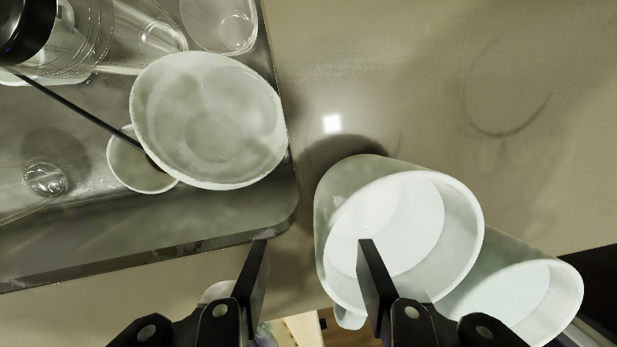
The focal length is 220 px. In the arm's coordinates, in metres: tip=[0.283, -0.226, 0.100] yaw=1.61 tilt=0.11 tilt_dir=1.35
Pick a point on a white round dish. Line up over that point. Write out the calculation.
White round dish: pixel (221, 136)
Spot straight below the gripper: (303, 200)
Offset right in the image ≈ -0.099 m
Offset up in the image ≈ 0.031 m
Image right, in the arm's axes = (cos(yaw), sin(yaw)) = (cos(1.61), sin(1.61)) = (-0.039, 0.999)
Image up, in the arm's axes = (-sin(yaw), cos(yaw)) = (-0.999, -0.039)
Move = offset right · image right + offset up · image up = -0.099 · (-0.039, 0.999) + 0.031 · (-0.999, -0.039) = (-0.027, -0.100) m
Target = tip + move = (0.283, -0.226) + (-0.027, -0.100) = (0.256, -0.326) m
Length of the move = √((-0.027)² + (-0.100)²) = 0.104 m
Lined up to begin with (within 0.02 m)? 0.104 ≥ 0.02, so no
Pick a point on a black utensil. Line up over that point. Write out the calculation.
Black utensil: pixel (68, 104)
Spot straight below the gripper: (303, 200)
Offset right in the image ≈ -0.246 m
Offset up in the image ≈ 0.073 m
Image right, in the arm's axes = (cos(yaw), sin(yaw)) = (cos(1.61), sin(1.61)) = (-0.039, 0.999)
Image up, in the arm's axes = (-sin(yaw), cos(yaw)) = (-0.999, -0.039)
Move = offset right · image right + offset up · image up = -0.246 · (-0.039, 0.999) + 0.073 · (-0.999, -0.039) = (-0.063, -0.249) m
Target = tip + move = (0.283, -0.226) + (-0.063, -0.249) = (0.220, -0.475) m
Length of the move = √((-0.063)² + (-0.249)²) = 0.257 m
Lined up to begin with (within 0.02 m)? 0.257 ≥ 0.02, so no
